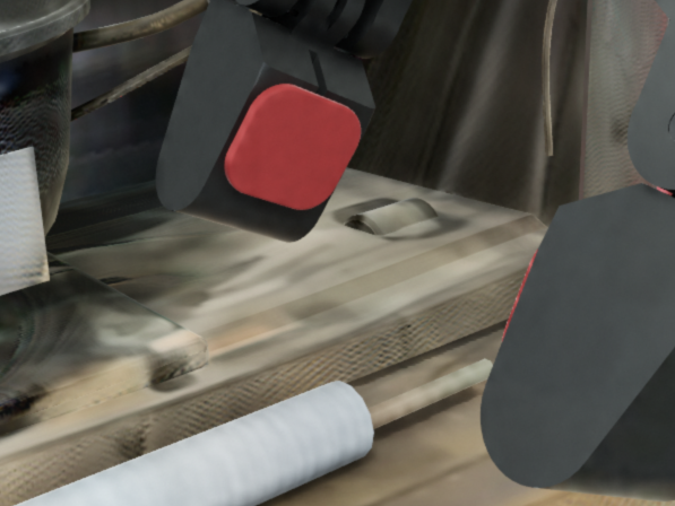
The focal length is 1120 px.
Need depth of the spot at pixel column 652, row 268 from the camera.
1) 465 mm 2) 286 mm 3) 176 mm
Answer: 3)
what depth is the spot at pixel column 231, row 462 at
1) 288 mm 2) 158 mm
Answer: 1)
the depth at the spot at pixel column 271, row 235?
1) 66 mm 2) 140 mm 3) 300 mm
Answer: 3)
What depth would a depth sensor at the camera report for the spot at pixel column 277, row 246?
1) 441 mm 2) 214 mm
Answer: 1)
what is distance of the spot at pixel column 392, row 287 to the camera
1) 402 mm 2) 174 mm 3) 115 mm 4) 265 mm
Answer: 1)
